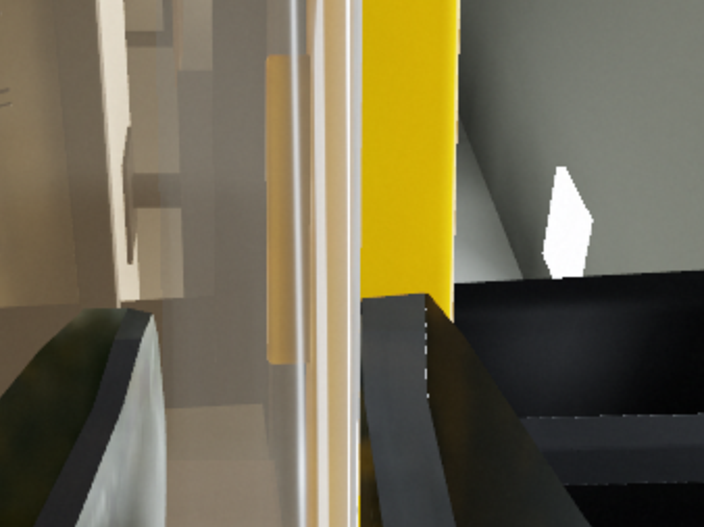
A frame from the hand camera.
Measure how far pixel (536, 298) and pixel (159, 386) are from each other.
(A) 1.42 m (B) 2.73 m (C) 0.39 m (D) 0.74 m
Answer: A
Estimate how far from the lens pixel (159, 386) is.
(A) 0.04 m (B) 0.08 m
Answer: B
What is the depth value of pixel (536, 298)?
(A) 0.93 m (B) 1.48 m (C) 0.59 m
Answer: B
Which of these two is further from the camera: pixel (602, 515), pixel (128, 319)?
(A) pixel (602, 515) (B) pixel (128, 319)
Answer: A
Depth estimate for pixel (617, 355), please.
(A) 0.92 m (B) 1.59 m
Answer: B
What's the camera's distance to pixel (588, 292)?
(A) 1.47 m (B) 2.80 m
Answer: A
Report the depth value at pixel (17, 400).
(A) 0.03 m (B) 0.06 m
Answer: B
